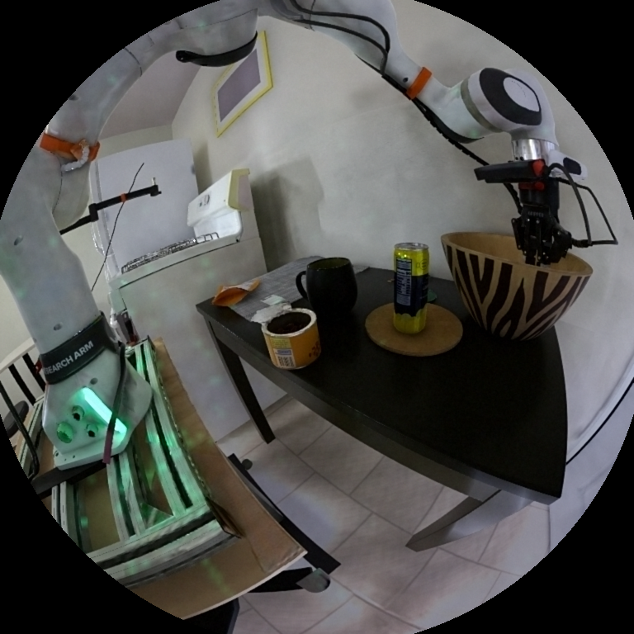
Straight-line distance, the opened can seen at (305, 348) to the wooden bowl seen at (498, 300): 296 millimetres.
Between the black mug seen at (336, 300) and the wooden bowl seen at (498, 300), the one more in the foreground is the wooden bowl.
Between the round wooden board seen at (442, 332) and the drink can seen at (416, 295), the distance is 89 millimetres.
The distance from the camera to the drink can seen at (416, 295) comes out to 323 millimetres.
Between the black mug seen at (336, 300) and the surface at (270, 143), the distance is 876 millimetres.
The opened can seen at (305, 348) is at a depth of 327 millimetres.
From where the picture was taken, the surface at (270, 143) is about 803 millimetres away.
